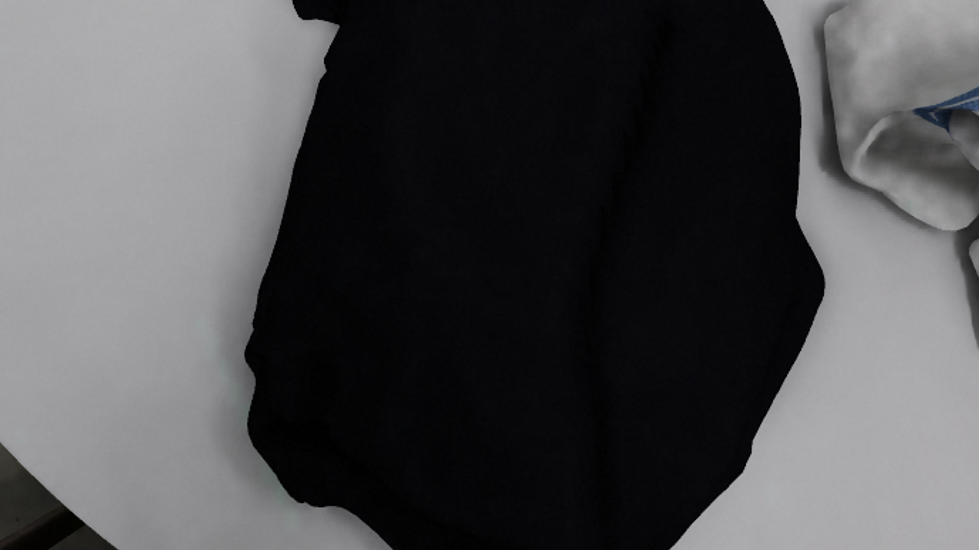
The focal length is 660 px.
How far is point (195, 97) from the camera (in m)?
0.313
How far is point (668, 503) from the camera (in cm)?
23.6
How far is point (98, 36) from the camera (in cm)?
31.5
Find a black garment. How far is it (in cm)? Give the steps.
Location: (561, 191)
Opposite edges: (301, 144), (799, 141)
Apparent size = √((799 - 301)² + (144 - 141)²) = 498 px
Real size ≈ 19.0 cm
Depth = focal length · real size / apparent size = 660 · 19.0 / 498 = 25.2 cm
